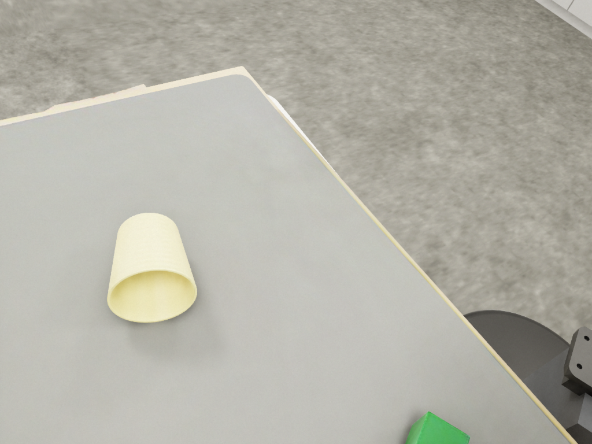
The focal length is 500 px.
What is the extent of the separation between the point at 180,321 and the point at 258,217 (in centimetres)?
15.5

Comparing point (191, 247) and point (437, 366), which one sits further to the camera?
point (191, 247)

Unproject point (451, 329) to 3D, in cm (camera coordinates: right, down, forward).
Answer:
(16.4, 11.4, 52.6)

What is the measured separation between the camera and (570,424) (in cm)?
50.0

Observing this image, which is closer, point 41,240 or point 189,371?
point 189,371

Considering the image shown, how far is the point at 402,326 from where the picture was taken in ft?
1.70

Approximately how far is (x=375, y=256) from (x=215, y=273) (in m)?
0.18

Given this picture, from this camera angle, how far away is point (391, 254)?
0.57 metres

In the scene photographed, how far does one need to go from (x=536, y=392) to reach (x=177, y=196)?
1.665 feet

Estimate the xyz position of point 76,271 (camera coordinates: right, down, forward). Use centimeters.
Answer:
(-21.4, 4.8, 48.5)

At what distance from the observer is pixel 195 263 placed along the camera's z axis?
517 mm

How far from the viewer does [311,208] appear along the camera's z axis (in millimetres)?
595

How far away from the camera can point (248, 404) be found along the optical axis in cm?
43.6

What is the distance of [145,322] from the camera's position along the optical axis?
46.5 centimetres

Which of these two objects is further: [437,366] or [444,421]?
[437,366]

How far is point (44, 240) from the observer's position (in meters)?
0.50

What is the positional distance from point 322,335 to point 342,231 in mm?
138

